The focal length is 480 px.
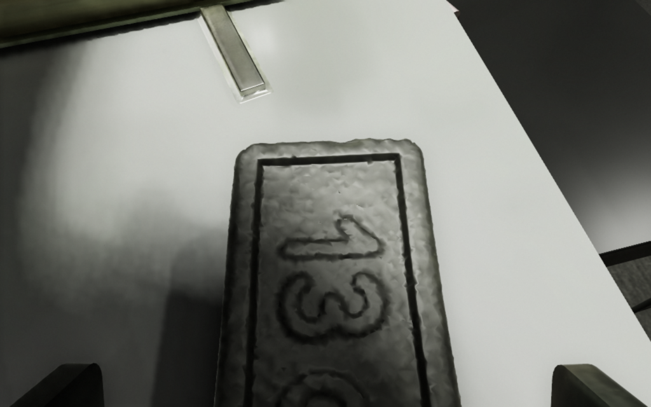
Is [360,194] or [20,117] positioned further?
[20,117]

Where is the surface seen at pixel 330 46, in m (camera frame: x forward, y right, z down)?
(0.190, 0.002, -0.062)

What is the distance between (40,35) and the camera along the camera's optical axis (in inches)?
7.49

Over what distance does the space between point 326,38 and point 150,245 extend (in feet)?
0.346

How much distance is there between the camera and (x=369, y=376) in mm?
99

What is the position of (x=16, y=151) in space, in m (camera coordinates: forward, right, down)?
(0.166, -0.107, -0.018)

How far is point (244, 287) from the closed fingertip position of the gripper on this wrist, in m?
0.027

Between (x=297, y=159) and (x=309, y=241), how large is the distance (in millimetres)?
24

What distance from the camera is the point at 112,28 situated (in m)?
0.198

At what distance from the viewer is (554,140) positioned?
0.769 feet

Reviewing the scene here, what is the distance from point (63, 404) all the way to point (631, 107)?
0.890 feet

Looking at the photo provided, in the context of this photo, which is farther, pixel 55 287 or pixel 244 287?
pixel 55 287

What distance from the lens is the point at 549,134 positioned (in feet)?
0.776

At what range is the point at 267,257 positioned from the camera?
0.114 meters

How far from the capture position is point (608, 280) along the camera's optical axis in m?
0.137

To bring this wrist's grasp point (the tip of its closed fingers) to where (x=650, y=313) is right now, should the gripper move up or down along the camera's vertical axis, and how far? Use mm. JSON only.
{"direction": "down", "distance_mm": 217}

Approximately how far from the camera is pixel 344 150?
0.419ft

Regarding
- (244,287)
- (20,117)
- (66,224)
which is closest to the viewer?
(244,287)

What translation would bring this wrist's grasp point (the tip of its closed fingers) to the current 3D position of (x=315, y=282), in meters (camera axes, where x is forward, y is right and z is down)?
(0.006, -0.002, -0.020)

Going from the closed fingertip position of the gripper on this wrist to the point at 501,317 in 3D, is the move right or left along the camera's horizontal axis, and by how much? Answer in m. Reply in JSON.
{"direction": "right", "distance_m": 0.048}

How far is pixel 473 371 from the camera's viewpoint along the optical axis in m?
0.125

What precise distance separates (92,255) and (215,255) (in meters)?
0.037

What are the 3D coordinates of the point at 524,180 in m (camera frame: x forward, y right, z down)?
(0.155, 0.064, -0.007)

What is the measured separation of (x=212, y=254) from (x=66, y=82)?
9.7 cm

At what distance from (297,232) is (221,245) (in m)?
0.038

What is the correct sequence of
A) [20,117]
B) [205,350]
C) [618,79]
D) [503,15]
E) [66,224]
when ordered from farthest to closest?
[503,15]
[618,79]
[20,117]
[66,224]
[205,350]
